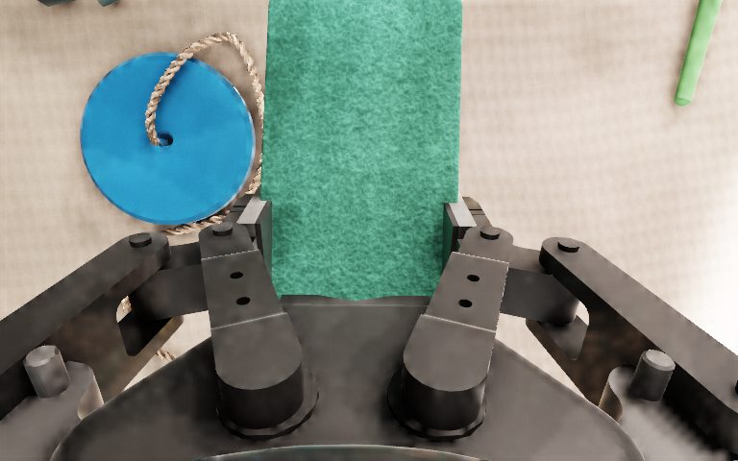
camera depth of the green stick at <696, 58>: 28.2 cm
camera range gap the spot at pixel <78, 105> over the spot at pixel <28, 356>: 21.1 cm
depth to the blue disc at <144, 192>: 27.5 cm
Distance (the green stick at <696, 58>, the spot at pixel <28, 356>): 36.0 cm
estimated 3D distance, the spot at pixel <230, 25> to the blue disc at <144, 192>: 11.8 cm
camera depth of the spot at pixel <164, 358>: 29.4 cm
